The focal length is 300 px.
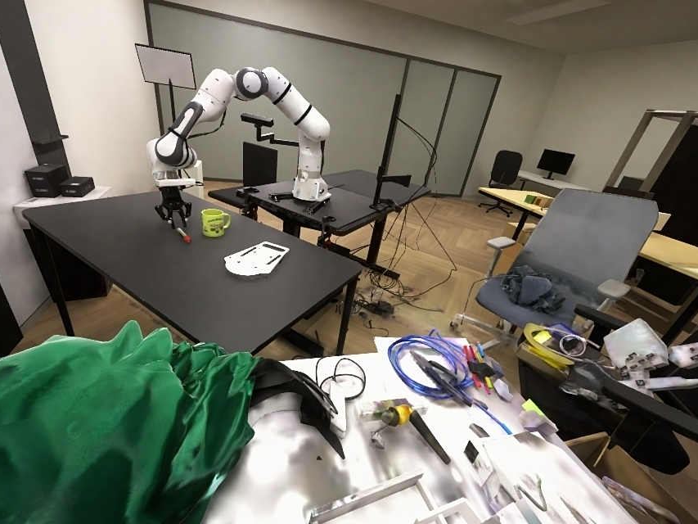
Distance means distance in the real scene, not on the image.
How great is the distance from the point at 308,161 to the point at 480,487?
1308mm

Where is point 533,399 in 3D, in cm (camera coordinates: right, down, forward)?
(68.6, 51.4, 114.4)

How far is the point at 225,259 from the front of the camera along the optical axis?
3.440 ft

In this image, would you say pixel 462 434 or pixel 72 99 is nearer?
pixel 462 434

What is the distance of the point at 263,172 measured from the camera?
2.884 metres

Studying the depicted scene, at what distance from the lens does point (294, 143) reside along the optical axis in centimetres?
181.4

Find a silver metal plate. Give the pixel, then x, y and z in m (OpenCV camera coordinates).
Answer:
(235, 265), at (-0.404, 0.011, 1.025)

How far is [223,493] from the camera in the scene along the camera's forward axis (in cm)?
47.8

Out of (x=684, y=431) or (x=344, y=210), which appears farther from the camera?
(x=344, y=210)

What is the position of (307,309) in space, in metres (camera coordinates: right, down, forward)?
(-0.133, 0.144, 0.910)

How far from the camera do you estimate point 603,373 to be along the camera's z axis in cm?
114.9

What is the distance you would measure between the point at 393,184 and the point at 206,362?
6.719 feet

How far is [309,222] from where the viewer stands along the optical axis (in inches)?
54.19

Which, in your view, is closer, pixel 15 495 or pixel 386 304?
pixel 15 495

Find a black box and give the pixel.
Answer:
[79,183]

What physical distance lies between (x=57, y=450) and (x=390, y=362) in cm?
64.9

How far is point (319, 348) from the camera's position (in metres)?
1.781

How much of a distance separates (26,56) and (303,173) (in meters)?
1.712

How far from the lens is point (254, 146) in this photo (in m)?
2.833
